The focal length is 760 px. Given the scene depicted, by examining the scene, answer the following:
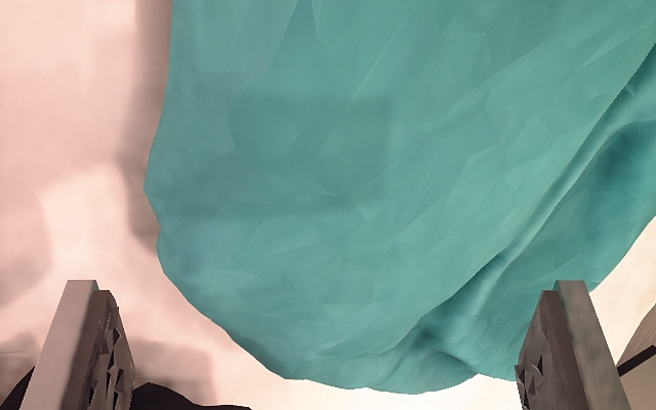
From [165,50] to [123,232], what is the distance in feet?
0.130

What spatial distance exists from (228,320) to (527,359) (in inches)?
2.43

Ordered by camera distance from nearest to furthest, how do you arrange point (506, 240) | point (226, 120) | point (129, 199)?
point (226, 120) → point (129, 199) → point (506, 240)

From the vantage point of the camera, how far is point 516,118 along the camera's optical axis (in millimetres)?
147

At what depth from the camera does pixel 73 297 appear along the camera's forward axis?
10.7 centimetres

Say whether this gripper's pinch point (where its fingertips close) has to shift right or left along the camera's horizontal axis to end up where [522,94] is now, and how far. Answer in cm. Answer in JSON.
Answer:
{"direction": "right", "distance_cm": 3.7}

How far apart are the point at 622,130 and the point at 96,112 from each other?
0.435 feet

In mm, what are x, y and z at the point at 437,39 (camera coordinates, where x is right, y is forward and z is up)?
(18, 122, 27)

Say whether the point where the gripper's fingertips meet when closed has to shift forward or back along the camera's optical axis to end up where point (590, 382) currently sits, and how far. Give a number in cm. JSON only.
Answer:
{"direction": "back", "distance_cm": 2.0}

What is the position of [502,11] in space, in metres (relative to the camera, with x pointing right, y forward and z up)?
(0.029, 0.127, 0.032)

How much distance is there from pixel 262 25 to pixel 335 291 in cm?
6.9

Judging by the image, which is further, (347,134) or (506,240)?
(506,240)

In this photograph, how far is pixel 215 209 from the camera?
0.402 feet

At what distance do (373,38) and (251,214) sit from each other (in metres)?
0.035

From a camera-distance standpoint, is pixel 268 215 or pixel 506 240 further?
pixel 506 240

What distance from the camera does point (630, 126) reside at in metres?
0.188

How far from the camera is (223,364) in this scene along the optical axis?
21.6cm

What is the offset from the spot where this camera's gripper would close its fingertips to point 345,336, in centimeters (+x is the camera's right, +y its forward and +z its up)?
(0.4, 5.9, -1.1)

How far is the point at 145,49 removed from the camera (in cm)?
11.5

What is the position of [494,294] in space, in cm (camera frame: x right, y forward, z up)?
(4.8, 21.7, -2.6)

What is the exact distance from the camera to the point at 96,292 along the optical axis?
10.8 centimetres

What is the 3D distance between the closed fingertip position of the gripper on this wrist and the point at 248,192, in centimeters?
2.5

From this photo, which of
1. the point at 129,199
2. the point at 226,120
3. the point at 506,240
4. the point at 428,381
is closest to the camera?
the point at 226,120

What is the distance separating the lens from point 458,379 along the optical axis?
10.53 inches

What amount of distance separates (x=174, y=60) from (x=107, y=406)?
4.9cm

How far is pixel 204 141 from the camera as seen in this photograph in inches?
4.41

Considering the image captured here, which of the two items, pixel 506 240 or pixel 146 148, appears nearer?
pixel 146 148
